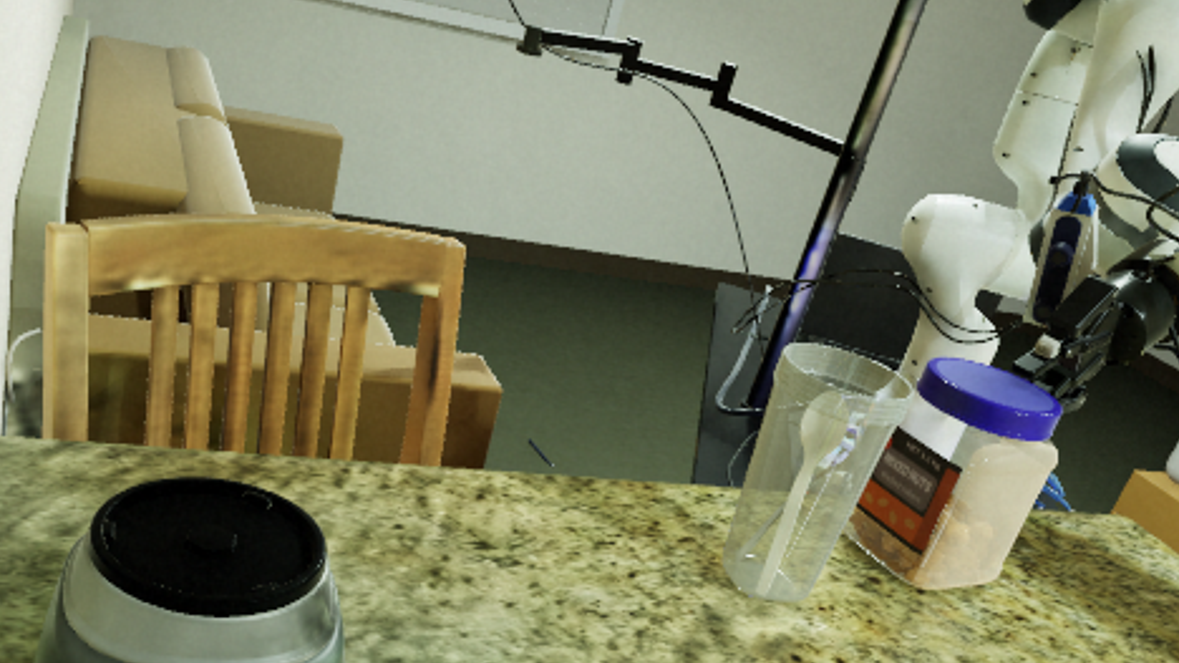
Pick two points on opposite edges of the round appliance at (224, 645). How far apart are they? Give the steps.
Actual size ≈ 15.1 cm
Edge pixels: (37, 645), (344, 645)
Size in the image = 344 - 37 = 307 px
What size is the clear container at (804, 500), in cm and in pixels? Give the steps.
Actual size ≈ 20.2 cm
Edge pixels: (771, 599), (853, 353)
Size in the image = √((853 - 771)² + (599 - 353)²) = 259 px
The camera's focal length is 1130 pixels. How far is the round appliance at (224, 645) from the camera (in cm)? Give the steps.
Distance from the camera = focal length × actual size / size in the image = 1130 × 15.1 / 307 = 55.6 cm
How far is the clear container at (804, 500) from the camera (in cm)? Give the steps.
Distance from the camera = focal length × actual size / size in the image = 1130 × 20.2 / 259 = 88.1 cm
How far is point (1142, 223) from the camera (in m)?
1.070
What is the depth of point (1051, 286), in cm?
109.3
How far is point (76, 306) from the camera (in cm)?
109.1
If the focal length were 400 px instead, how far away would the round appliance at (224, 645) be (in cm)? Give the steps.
Distance from the camera = focal length × actual size / size in the image = 400 × 15.1 / 307 = 19.7 cm
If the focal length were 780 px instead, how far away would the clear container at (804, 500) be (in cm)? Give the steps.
Distance from the camera = focal length × actual size / size in the image = 780 × 20.2 / 259 = 60.8 cm
